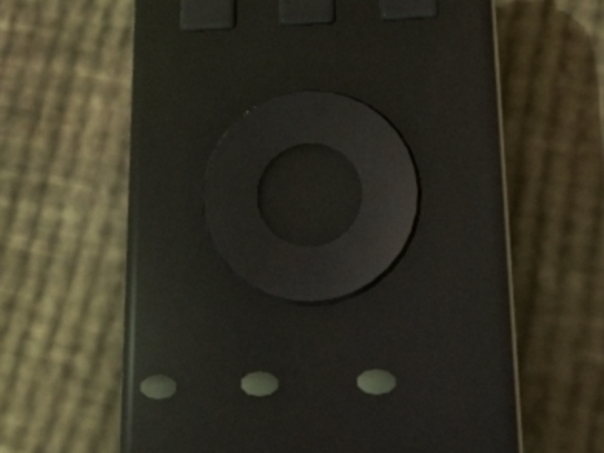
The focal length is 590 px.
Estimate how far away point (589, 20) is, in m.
0.114
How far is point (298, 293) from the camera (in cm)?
7.6
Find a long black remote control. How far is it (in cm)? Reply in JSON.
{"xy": [370, 105], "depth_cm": 8.0}
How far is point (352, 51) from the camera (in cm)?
8.1
